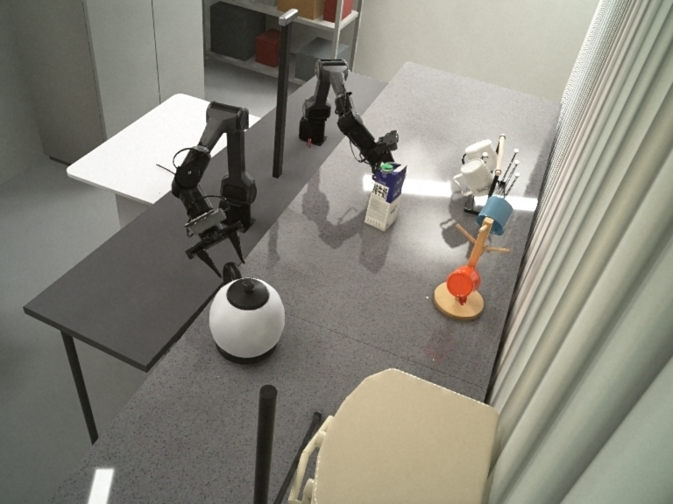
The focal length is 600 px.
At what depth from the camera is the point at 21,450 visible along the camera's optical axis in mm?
2012

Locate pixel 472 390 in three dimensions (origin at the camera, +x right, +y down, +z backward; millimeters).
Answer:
(317, 323, -1386)

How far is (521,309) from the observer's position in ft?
4.72

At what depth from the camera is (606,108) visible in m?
1.21

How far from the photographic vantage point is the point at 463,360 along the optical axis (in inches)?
57.12

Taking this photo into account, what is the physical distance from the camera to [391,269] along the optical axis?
1671 mm

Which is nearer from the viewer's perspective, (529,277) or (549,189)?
(529,277)

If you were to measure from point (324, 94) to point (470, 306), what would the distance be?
96.8 cm

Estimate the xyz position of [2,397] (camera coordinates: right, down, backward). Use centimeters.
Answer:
(-120.7, 52.7, -215.1)

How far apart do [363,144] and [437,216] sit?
0.33 metres

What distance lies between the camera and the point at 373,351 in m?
1.44

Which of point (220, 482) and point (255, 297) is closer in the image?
point (220, 482)

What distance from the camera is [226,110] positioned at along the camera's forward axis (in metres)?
1.53

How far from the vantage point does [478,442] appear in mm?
986

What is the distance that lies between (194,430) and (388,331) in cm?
53.1

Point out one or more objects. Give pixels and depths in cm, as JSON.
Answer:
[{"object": "black wire cup rack", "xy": [497, 171], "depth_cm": 179.6}, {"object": "kettle", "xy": [248, 332], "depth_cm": 128.5}, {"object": "blue mug", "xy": [500, 214], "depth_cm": 143.3}, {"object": "orange mug", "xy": [457, 281], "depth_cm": 145.3}]

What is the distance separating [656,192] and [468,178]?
1.27 metres

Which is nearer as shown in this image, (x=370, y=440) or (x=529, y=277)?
(x=370, y=440)
